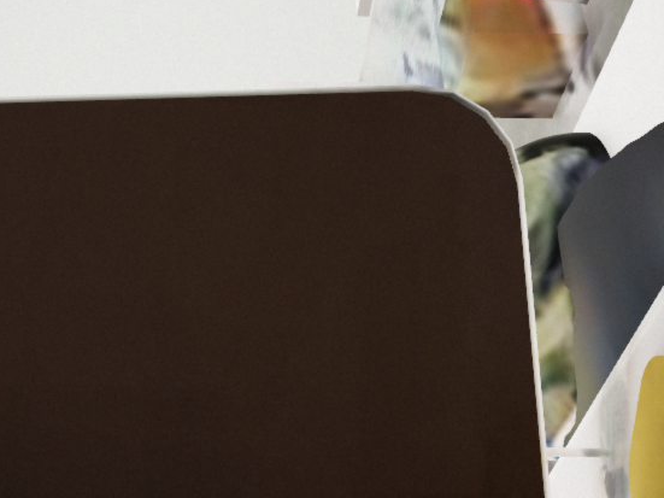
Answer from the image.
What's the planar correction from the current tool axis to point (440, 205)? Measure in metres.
Right 0.031 metres, up 0.016 metres

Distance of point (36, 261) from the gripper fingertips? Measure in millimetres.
15 millimetres

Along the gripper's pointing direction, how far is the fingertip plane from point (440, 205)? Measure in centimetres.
0.8 centimetres

